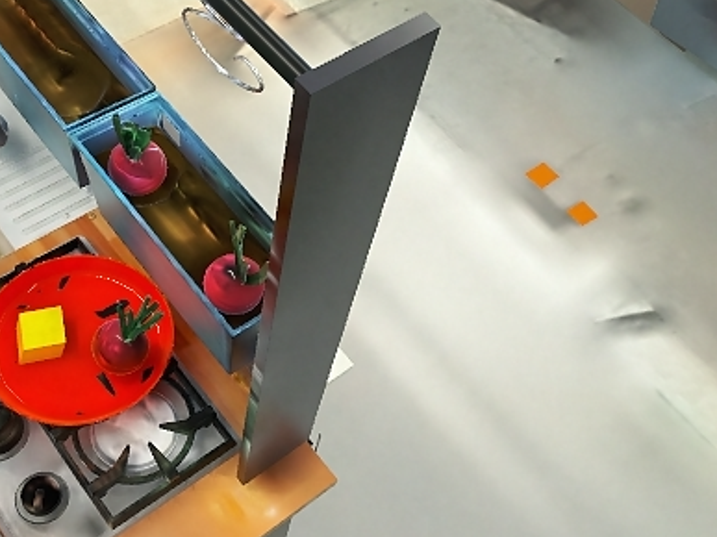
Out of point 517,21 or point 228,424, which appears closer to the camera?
point 228,424

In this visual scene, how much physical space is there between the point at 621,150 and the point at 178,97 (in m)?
0.919

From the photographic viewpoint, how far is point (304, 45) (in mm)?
1998

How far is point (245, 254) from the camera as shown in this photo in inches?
33.73

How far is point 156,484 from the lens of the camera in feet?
2.805

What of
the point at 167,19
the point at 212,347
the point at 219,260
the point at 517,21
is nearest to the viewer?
the point at 219,260

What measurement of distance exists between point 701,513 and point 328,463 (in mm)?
620

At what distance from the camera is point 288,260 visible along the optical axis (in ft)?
1.770

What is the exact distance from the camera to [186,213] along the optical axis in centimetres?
86.9

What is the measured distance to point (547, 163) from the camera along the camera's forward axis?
6.275ft

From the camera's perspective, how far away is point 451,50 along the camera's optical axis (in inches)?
80.74

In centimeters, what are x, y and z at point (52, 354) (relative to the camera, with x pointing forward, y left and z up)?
(87.5, 29.2, -8.2)

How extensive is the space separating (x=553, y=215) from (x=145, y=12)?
0.960 metres

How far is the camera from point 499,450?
5.100 ft

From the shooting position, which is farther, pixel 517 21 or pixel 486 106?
pixel 517 21

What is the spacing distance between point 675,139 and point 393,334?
0.803 meters

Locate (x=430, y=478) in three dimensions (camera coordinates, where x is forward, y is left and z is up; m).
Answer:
(1.510, -0.117, -0.342)
